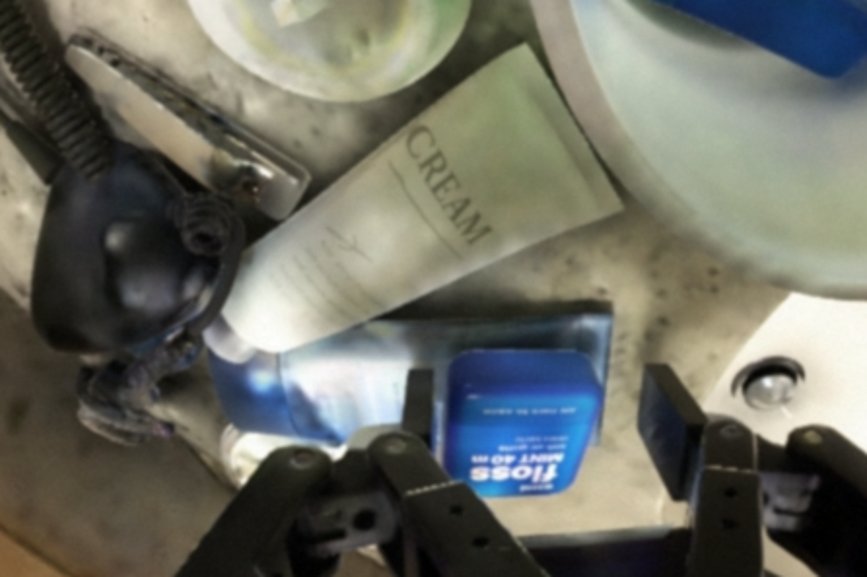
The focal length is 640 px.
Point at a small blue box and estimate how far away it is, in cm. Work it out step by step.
Position in the image: (529, 434)
Endpoints: (441, 423), (596, 423)
Size in pixels = 596 - 441 = 155 px
Real size: about 4.2 cm
Distance = focal length * real size / size in pixels = 640 * 4.2 / 155 = 17.3 cm
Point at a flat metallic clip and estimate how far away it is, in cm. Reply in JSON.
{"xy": [253, 162], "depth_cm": 15.2}
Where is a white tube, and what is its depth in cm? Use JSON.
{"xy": [409, 234], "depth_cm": 14.1}
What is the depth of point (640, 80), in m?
0.077
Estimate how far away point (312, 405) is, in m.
0.181
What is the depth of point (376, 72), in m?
0.117
